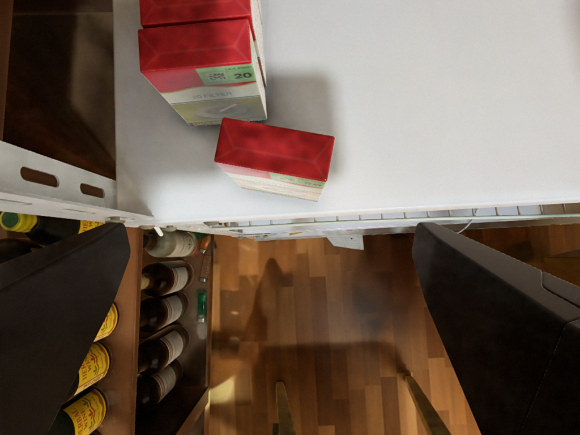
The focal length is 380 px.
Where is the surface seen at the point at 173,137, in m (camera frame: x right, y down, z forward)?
(-0.084, -0.057, 0.275)

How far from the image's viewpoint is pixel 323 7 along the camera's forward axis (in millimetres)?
280

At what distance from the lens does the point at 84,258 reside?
0.084m

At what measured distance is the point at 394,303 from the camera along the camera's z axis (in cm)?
114.4

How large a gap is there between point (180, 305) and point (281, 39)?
878 mm

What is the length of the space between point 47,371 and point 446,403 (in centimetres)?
126.8

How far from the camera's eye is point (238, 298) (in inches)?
45.59

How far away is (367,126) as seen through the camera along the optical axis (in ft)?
0.893

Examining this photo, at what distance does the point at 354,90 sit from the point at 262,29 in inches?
3.20

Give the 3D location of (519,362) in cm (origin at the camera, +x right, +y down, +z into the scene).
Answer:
(3.8, 2.4, 6.4)

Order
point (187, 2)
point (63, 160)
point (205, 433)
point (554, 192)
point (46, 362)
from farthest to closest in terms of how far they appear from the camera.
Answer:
1. point (205, 433)
2. point (63, 160)
3. point (554, 192)
4. point (187, 2)
5. point (46, 362)

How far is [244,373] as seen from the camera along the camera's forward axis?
114.1 centimetres

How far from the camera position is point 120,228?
0.329 feet

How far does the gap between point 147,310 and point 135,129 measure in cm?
69.0

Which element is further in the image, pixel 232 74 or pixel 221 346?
pixel 221 346

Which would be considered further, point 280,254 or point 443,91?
point 280,254

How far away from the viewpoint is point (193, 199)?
27.2 centimetres
